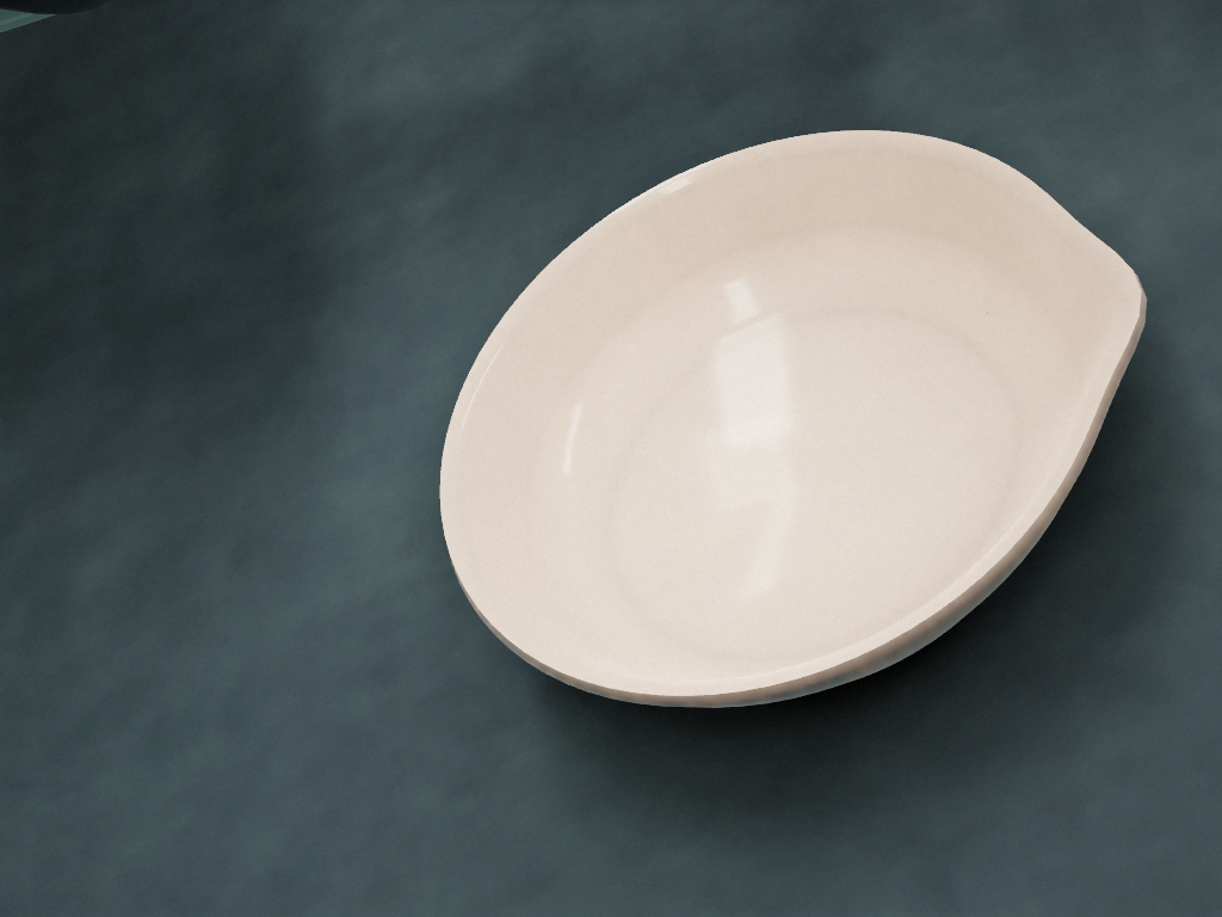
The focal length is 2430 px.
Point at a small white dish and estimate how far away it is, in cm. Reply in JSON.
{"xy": [833, 338], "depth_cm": 30.8}
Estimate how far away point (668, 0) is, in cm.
37.3
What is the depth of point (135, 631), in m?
0.336
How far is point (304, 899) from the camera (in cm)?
29.6
